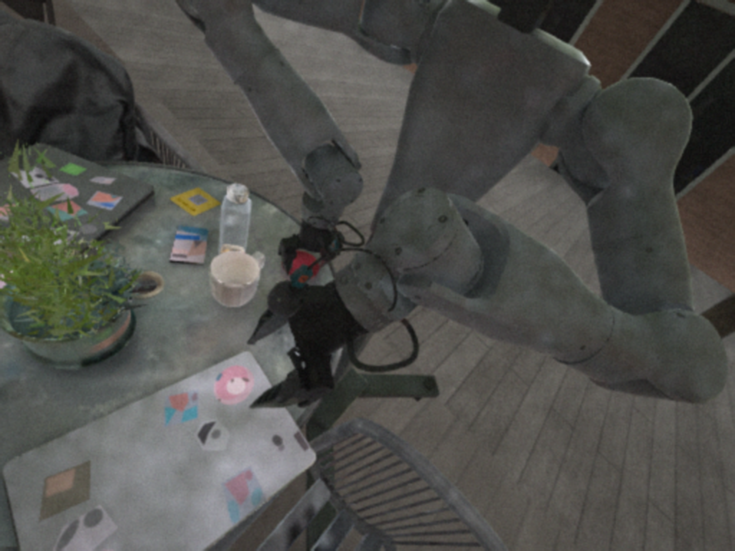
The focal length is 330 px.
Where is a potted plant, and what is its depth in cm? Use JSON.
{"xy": [78, 336], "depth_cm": 42.6}
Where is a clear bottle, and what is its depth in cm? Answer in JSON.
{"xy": [233, 236], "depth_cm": 63.9}
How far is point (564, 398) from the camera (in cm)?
185.1
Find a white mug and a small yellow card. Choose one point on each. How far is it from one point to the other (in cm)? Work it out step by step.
White mug: pixel (234, 290), depth ≈ 58.7 cm
Small yellow card: pixel (198, 198), depth ≈ 81.0 cm
Offset in the image plane ≈ 28.1 cm
Depth offset = 81.0 - 58.7 = 22.3 cm
Distance = sqrt(offset in the image plane^2 + depth offset^2) = sqrt(28.1^2 + 22.3^2) = 35.9 cm
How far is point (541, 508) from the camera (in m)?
1.366
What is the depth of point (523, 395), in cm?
175.0
